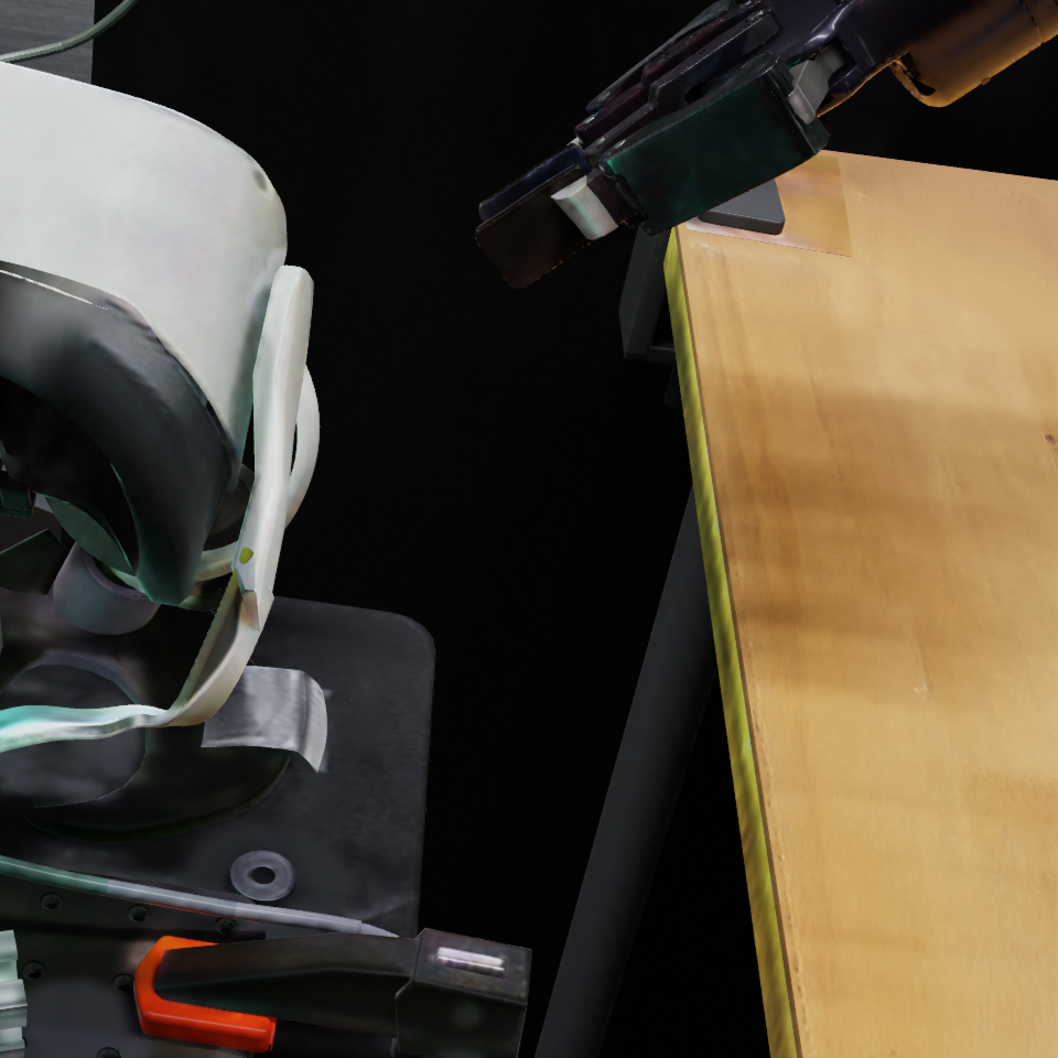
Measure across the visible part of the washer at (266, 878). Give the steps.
True span ≈ 2.0 cm
Opposite edges: (229, 878), (296, 878)
Apparent span = 296 - 229 = 67 px
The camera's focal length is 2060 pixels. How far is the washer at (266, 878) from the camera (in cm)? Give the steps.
Depth = focal length * true span / apparent span = 2060 * 2.0 / 67 = 61.5 cm
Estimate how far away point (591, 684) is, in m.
1.284
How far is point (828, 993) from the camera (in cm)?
59.7
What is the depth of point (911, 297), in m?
0.915
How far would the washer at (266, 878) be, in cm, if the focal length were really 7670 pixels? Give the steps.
Depth = focal length * true span / apparent span = 7670 * 2.0 / 67 = 229.0 cm
